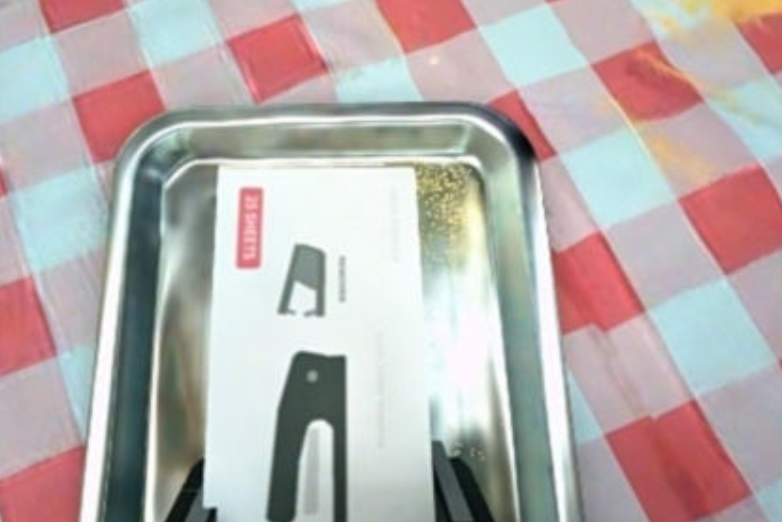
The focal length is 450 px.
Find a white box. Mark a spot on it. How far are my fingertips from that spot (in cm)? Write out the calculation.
Where the fingertips would meet: at (331, 471), depth ~ 14.5 cm
White box: at (283, 306), depth ~ 12.5 cm
Ahead = object depth - fingertip depth = 12.5 - 14.5 = -2.0 cm
Right of the fingertips ~ -1.3 cm
Down from the fingertips ~ -5.2 cm
Total distance = sqrt(ahead**2 + right**2 + down**2) = sqrt((-2.0)**2 + (-1.3)**2 + (-5.2)**2) = 5.7 cm
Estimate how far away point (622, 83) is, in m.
0.22
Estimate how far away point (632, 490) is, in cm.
18.4
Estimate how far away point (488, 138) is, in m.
0.20
